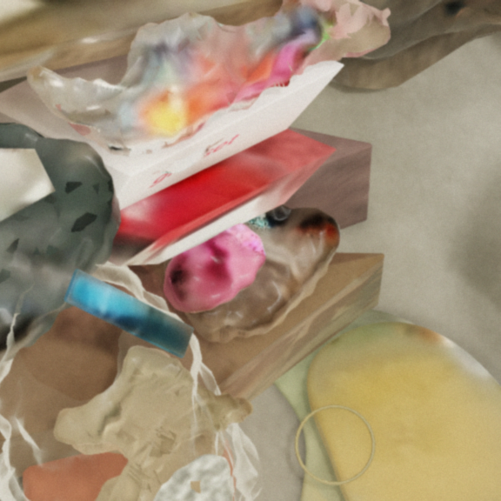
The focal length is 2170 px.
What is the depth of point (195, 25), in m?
1.297
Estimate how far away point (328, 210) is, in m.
1.589
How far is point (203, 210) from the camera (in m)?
1.366
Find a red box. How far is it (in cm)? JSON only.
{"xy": [247, 179], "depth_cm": 138.3}
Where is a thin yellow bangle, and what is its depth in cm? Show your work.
Location: (344, 481)
Endpoints: (335, 404), (335, 485)
Apparent size = 485 - 404 = 81 px
Actual size ≈ 5.9 cm
Distance = focal length * actual size / apparent size = 2170 * 5.9 / 81 = 158.1 cm
